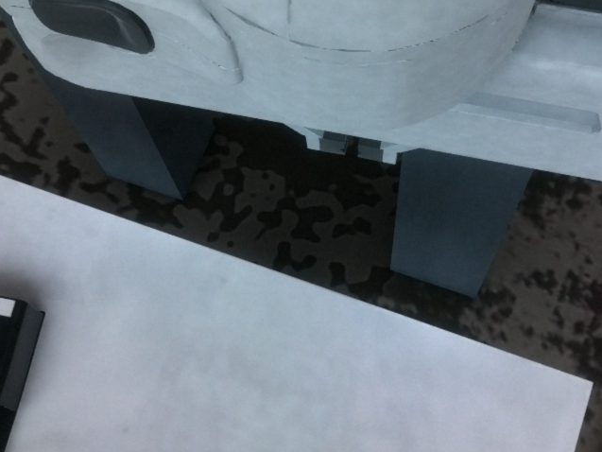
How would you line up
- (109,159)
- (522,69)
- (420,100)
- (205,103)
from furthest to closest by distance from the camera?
1. (109,159)
2. (205,103)
3. (522,69)
4. (420,100)

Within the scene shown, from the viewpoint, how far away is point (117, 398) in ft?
2.173

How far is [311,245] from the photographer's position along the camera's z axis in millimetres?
1487

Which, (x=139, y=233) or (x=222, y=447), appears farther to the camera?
(x=139, y=233)

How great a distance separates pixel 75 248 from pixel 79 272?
20mm

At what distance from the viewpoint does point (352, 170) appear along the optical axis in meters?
1.526

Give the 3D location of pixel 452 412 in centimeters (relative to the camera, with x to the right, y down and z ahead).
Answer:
(10.6, 13.1, 64.5)

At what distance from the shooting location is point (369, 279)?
1.462m

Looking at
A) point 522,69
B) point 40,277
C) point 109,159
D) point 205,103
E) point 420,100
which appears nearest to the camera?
point 420,100

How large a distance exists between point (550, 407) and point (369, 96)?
493 mm

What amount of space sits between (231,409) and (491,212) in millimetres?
543

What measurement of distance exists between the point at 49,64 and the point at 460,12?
6.19 inches

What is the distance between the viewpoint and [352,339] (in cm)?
66.6

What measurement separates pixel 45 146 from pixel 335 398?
3.491 ft

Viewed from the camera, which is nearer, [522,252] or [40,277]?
[40,277]

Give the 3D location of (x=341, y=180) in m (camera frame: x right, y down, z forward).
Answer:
(0.067, -0.076, 1.522)

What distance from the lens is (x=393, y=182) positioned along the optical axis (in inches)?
59.64

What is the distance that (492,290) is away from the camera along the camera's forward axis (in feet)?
4.737

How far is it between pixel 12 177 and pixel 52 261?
917 mm

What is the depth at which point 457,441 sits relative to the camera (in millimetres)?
638

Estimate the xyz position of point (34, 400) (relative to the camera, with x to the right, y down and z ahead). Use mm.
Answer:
(-193, 126, 666)

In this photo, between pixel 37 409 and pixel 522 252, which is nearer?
pixel 37 409

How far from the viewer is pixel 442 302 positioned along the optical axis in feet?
4.734
